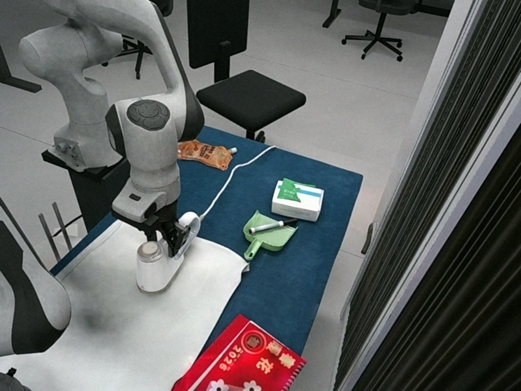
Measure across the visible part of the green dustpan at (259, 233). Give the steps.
True size ≈ 11.6 cm
Edge pixels: (246, 223), (280, 249)
Apparent size = sqrt((280 - 246)^2 + (249 - 223)^2) = 43 px
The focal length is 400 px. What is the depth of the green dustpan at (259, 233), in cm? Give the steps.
Distance = focal length * true size / apparent size = 400 * 11.6 / 43 = 107.9 cm
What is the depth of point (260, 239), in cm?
103.7
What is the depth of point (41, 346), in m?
0.490
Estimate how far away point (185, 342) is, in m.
0.807
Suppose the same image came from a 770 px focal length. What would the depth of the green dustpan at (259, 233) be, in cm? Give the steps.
Distance = focal length * true size / apparent size = 770 * 11.6 / 43 = 207.7 cm
